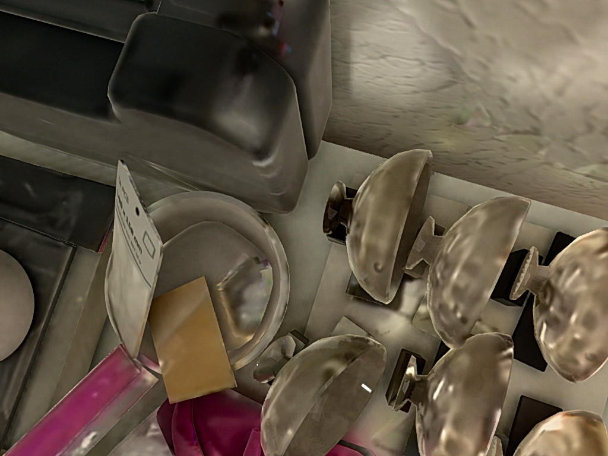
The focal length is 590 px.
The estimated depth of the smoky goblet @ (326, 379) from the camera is 31.7 cm.
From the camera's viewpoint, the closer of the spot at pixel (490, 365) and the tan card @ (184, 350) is the spot at pixel (490, 365).
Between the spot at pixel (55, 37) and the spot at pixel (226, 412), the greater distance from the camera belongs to the spot at pixel (226, 412).
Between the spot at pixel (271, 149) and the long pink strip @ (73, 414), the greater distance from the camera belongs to the long pink strip @ (73, 414).
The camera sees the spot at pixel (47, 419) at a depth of 37.5 cm.
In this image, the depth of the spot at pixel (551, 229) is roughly 42.0 cm.
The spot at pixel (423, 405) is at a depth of 34.3 cm.
